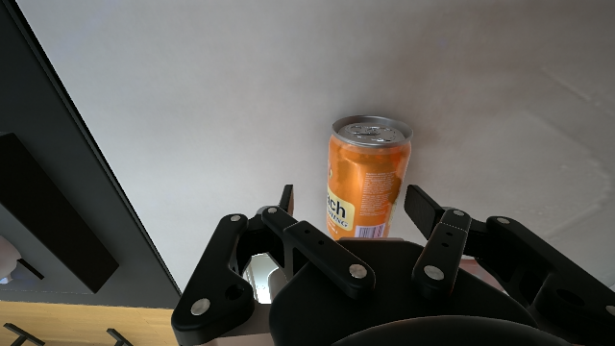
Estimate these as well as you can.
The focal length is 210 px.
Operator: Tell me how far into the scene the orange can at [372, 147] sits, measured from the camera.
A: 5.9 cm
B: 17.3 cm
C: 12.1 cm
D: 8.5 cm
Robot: C: 12.1 cm
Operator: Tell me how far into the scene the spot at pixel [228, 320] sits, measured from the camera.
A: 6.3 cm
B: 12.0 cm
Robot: A: 6.3 cm
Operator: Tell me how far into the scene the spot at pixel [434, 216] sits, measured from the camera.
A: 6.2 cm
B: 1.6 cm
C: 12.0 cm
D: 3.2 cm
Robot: C: 12.0 cm
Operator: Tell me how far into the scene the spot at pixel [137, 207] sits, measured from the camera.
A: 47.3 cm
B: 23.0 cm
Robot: B: 23.0 cm
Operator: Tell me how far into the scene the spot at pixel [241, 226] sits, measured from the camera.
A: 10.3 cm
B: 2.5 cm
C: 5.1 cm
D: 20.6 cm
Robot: A: 10.3 cm
